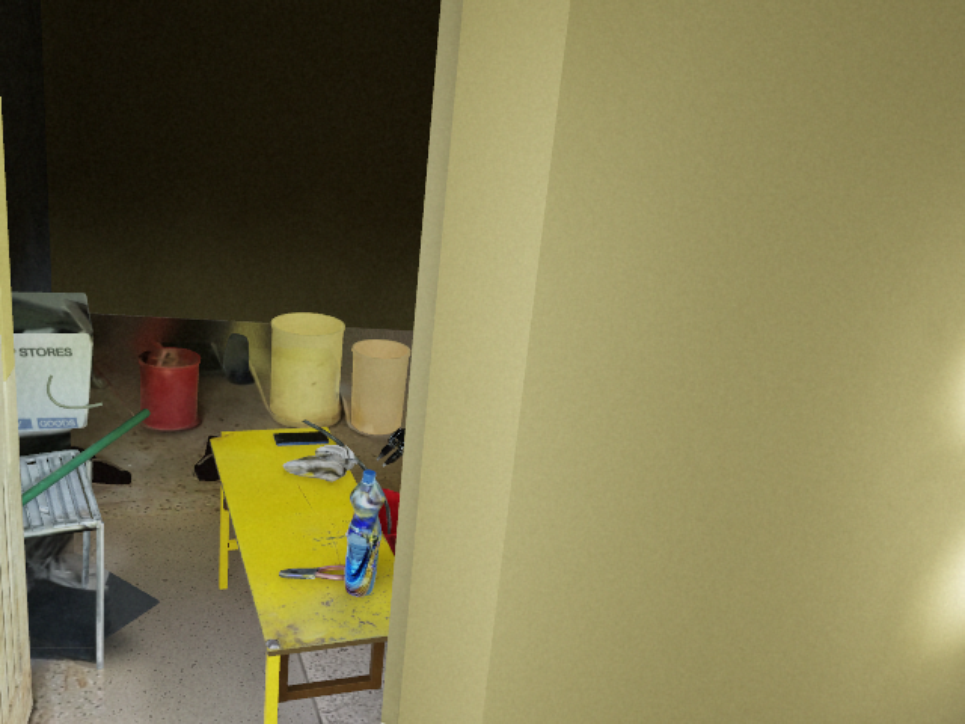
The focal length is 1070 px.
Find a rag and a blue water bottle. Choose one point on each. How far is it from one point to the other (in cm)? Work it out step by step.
Rag: pixel (333, 469), depth ≈ 301.8 cm
Blue water bottle: pixel (367, 546), depth ≈ 242.8 cm
Difference in the image plane ≈ 19.5 cm
Depth difference = 301.8 - 242.8 = 59.0 cm
Distance = √(difference in the image plane² + depth difference²) = √(19.5² + 59.0²) = 62.1 cm
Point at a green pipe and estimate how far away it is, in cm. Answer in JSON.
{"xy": [91, 454], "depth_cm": 312.7}
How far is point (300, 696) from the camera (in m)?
2.423
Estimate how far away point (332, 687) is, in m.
2.444
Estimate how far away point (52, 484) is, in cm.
295.1
